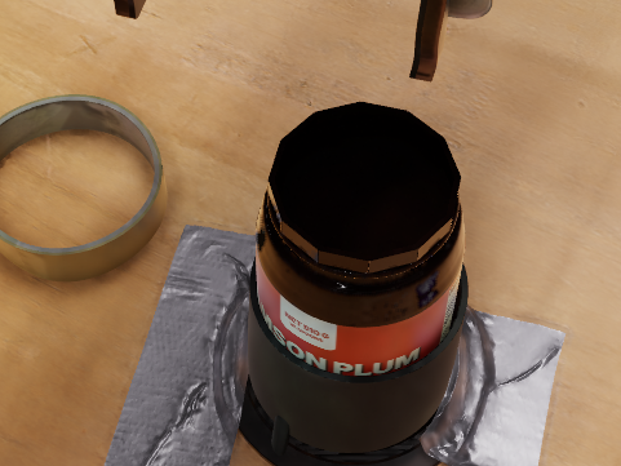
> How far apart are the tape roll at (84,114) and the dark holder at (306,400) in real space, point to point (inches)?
7.2
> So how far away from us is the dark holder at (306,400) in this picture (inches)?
17.8
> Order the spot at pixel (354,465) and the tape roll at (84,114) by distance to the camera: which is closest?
spot at pixel (354,465)
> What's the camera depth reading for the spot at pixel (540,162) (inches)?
22.2
